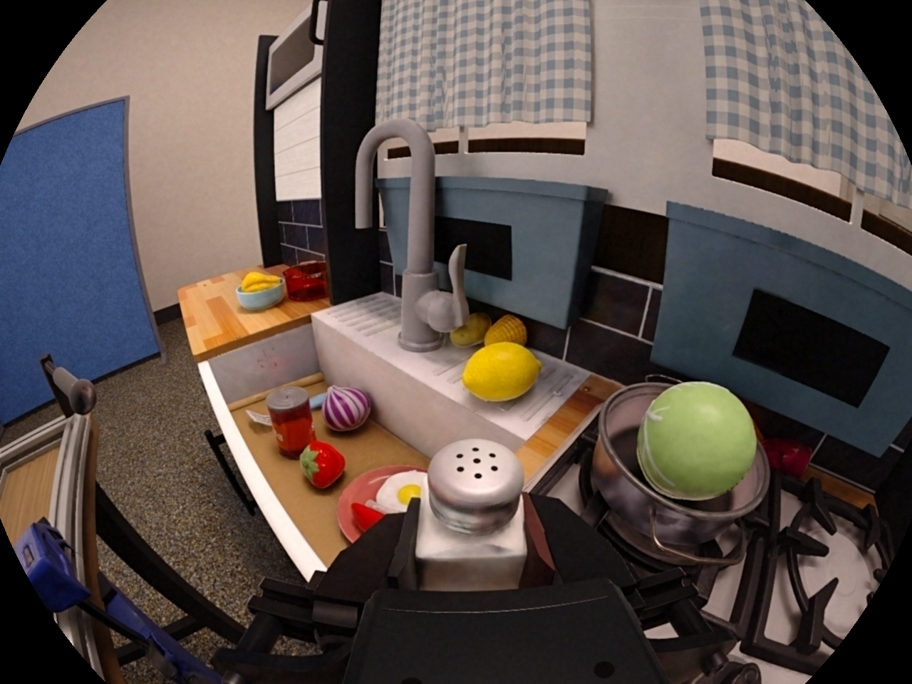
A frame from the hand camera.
[request] The tap spout at (401, 126) closer than 0.4 m to the fingertips? (Y/N)
[reply] Y.
[request] Estimate how far the grey faucet handle at (444, 306) sits to the left or right of the gripper tips. (Unit: metres)
[reply] Left 0.014 m.
[request] Compute the lateral displacement of the green cabbage at (697, 464) from the center of the fingertips. (Unit: metres)
[reply] Right 0.089 m.
[request] How far are the pincers' tips from the lemon at (496, 363) (metres)?
[reply] 0.150 m.
[request] State the distance between the gripper fingertips and the red toy fruit at (315, 460). (Unit: metres)
[reply] 0.209 m.
